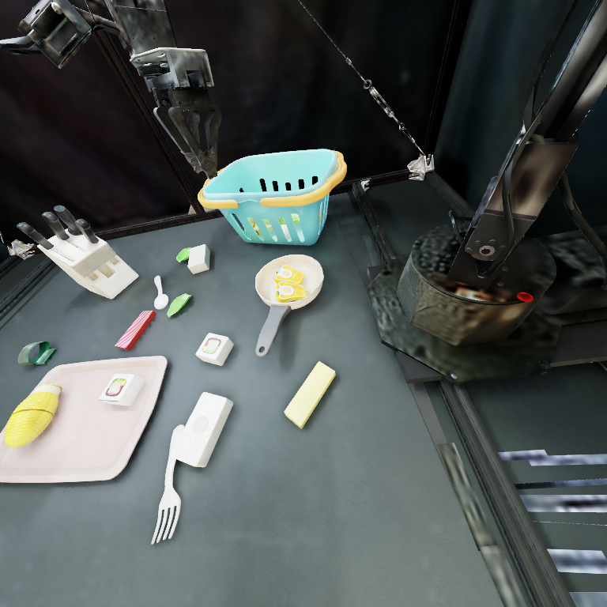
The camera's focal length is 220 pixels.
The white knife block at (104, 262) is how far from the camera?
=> around 43.2 centimeters
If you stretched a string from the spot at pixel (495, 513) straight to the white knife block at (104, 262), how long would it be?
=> around 66.5 centimeters
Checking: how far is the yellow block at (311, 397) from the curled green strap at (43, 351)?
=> around 50.8 centimeters
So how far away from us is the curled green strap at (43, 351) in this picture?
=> around 39.7 centimeters
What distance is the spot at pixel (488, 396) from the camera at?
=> around 23.9 centimeters
